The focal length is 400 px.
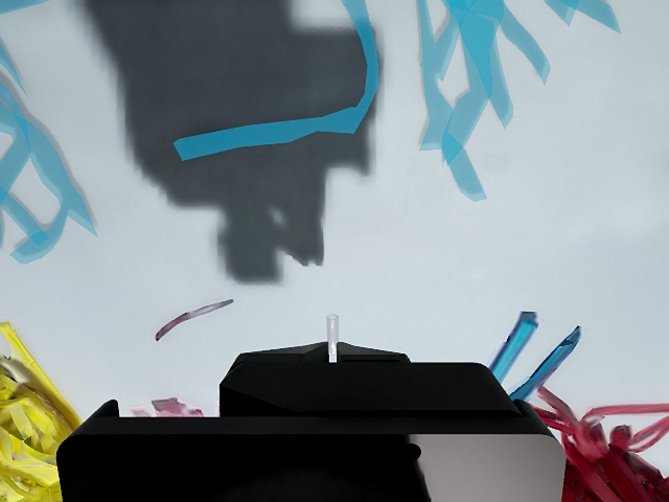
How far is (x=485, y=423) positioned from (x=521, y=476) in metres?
0.012

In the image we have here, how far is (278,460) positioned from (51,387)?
263 mm

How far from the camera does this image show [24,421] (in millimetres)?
255

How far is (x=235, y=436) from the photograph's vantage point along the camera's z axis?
7.9 centimetres

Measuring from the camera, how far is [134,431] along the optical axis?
81mm

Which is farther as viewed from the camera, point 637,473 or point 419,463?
point 637,473

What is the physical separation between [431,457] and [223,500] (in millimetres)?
40

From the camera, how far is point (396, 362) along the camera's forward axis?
10.4cm

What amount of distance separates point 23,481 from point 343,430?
0.280m

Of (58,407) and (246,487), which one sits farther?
(58,407)

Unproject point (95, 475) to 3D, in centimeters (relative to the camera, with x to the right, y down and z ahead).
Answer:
(-4.8, 4.5, 8.2)

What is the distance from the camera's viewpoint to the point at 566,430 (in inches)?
10.25

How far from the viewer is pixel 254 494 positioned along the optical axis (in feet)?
0.234

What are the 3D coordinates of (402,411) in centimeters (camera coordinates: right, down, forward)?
(1.5, 3.4, 8.3)

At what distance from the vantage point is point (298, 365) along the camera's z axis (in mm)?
104

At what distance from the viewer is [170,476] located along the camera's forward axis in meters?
0.081
